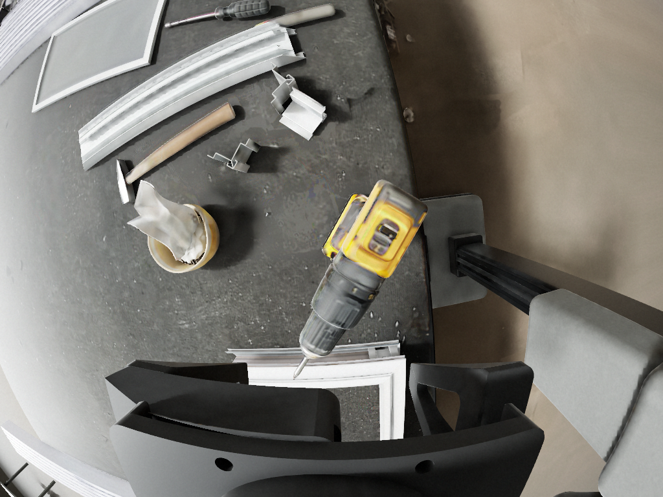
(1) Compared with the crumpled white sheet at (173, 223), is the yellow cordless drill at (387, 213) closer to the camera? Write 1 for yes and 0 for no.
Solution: 1
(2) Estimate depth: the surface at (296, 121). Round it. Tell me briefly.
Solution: The depth at the surface at (296, 121) is 16 inches.
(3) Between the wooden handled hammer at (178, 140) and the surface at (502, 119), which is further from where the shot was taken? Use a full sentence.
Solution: Looking at the surface at (502, 119) and the wooden handled hammer at (178, 140), the one further back is the surface at (502, 119).
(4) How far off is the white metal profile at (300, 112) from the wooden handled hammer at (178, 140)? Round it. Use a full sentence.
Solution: The white metal profile at (300, 112) lies at a distance from the wooden handled hammer at (178, 140) of about 8 inches.
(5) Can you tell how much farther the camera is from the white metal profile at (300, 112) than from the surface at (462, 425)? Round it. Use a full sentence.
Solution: Compared with the surface at (462, 425), the white metal profile at (300, 112) is farther from the lens by 13 inches.
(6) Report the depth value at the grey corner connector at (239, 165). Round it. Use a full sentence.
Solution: The grey corner connector at (239, 165) is at a depth of 16 inches.
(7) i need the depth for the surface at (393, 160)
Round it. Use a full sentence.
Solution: The camera is separated from the surface at (393, 160) by 17 inches.
